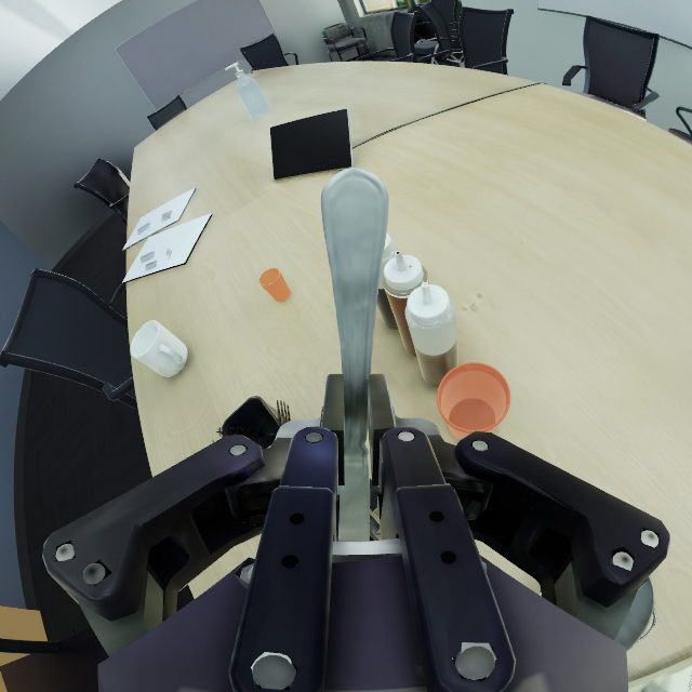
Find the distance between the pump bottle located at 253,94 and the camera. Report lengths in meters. 1.227 meters
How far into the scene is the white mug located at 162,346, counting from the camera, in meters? 0.523 meters
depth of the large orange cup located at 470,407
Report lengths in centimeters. 38.9 centimeters
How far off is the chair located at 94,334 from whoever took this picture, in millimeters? 897 millimeters
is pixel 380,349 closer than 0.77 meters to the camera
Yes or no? yes
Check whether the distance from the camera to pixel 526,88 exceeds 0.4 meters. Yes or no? yes
